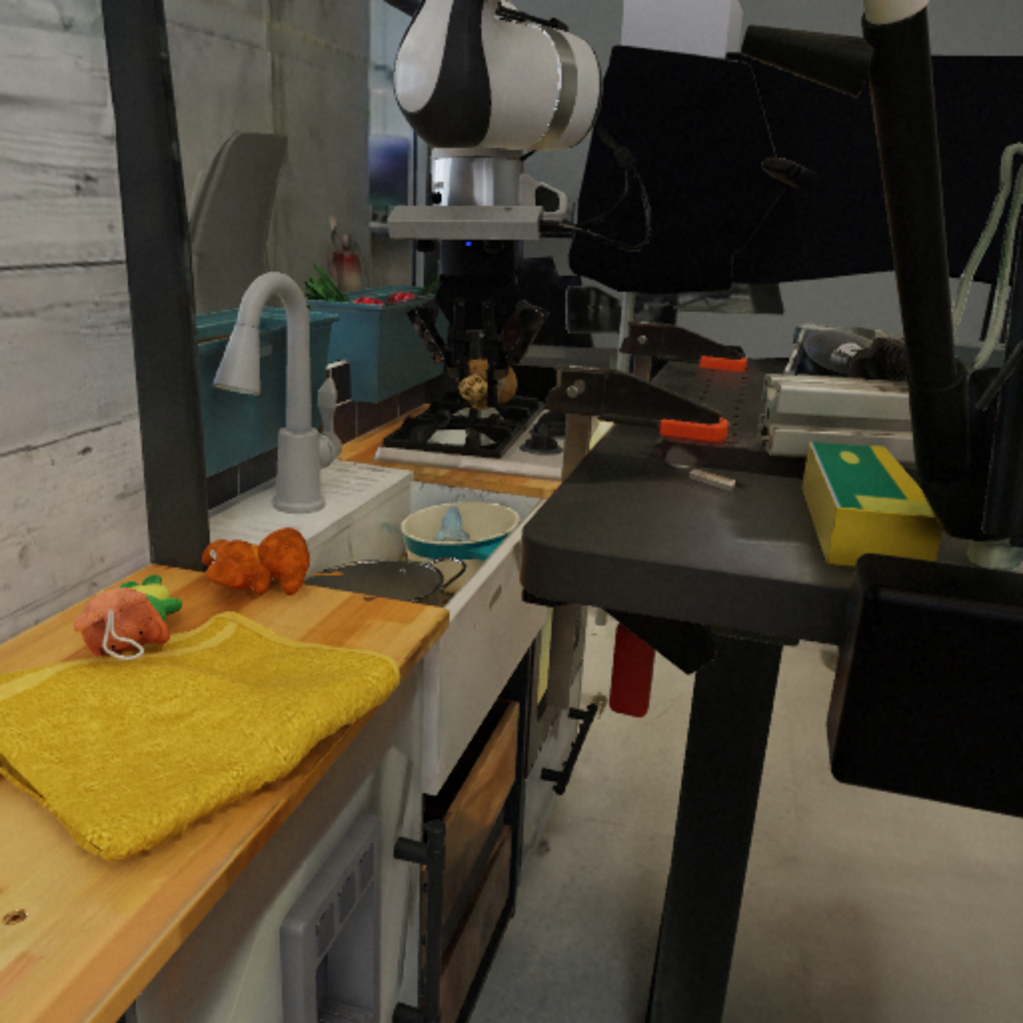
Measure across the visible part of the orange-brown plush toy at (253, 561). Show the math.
Physical span ≈ 8.2 cm
Endpoints: (202, 561), (309, 561)
Apparent span = 309 - 202 = 107 px
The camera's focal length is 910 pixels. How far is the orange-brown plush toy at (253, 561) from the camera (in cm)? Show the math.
Distance from the camera = focal length × physical span / apparent span = 910 × 8.2 / 107 = 69.7 cm
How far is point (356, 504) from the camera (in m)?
0.888
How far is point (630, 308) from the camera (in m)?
1.774
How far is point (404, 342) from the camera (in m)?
1.134
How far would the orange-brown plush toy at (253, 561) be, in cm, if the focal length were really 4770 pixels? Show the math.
Distance from the camera = focal length × physical span / apparent span = 4770 × 8.2 / 107 = 365.6 cm
